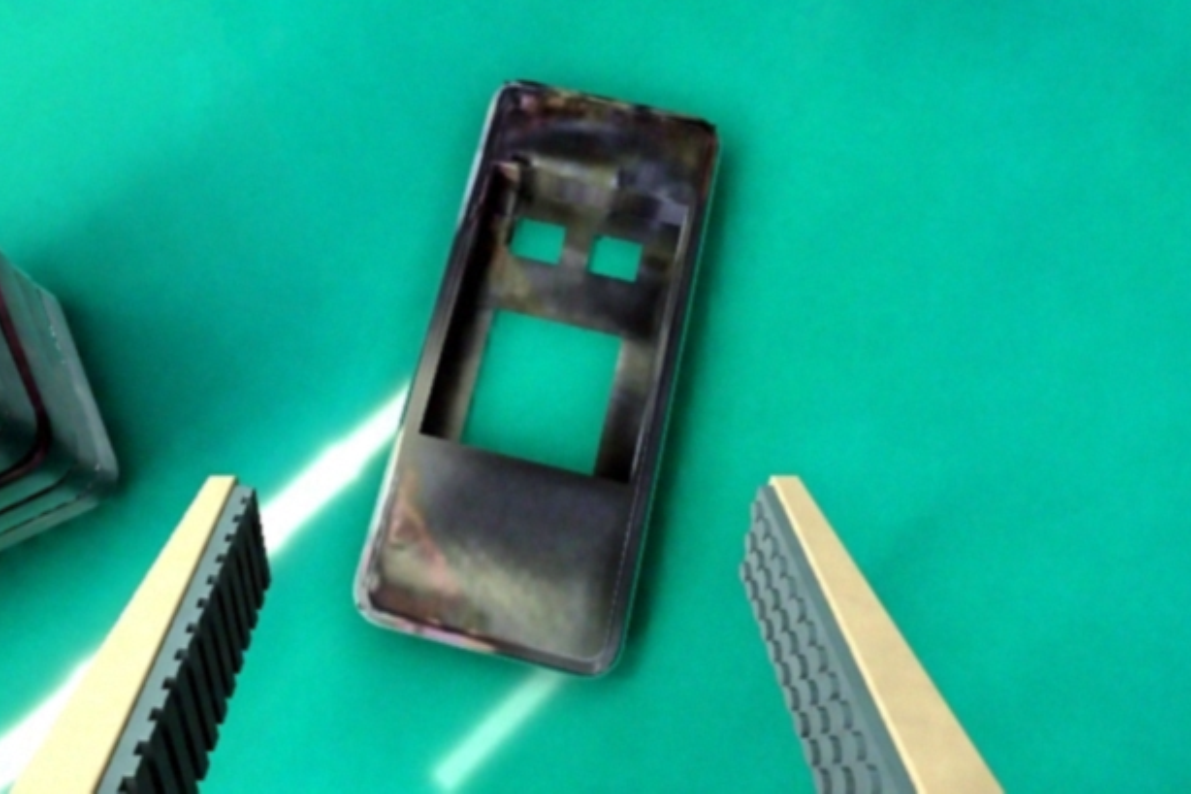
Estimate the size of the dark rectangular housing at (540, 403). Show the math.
True size: about 12.8 cm
Endpoints: (479, 652), (617, 99)
Size in pixels = sqrt((617 - 479)^2 + (652 - 99)^2) = 570 px
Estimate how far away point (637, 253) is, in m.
0.203
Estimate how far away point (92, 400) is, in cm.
18.9
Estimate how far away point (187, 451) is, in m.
0.190
